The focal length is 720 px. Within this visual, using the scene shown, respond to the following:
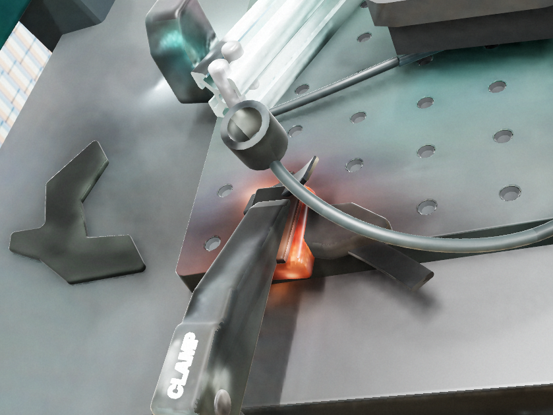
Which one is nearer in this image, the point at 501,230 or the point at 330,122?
the point at 501,230

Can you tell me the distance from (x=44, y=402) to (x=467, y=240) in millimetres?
157

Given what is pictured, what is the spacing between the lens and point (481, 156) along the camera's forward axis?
0.229 m

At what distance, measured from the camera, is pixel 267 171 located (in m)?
0.266

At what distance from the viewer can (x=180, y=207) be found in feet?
0.956

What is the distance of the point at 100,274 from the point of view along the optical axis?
0.279 m

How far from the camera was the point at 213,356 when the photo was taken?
180 mm

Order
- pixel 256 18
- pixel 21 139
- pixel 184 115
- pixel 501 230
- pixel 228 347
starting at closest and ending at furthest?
1. pixel 228 347
2. pixel 501 230
3. pixel 256 18
4. pixel 184 115
5. pixel 21 139

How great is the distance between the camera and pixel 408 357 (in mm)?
205

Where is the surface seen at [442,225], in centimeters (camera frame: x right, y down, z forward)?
(5.0, 0.6, 21.7)

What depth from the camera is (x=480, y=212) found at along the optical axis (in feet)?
0.703

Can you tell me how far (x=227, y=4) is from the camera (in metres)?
0.394

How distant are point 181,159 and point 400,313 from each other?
0.136 metres

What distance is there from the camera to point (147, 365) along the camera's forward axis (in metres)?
0.242

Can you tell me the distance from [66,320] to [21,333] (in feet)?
0.066

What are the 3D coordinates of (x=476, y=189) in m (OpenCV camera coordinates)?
(0.062, -0.006, 0.221)

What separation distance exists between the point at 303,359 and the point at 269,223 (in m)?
0.043

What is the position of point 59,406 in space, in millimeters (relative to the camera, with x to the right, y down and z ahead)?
(-74, 67, 245)

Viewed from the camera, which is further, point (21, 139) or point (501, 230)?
point (21, 139)

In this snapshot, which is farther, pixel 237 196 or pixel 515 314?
pixel 237 196

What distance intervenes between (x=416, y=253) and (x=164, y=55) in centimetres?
14.0

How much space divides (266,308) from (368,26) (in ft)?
0.444

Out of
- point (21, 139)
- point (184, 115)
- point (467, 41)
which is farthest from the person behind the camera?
point (21, 139)
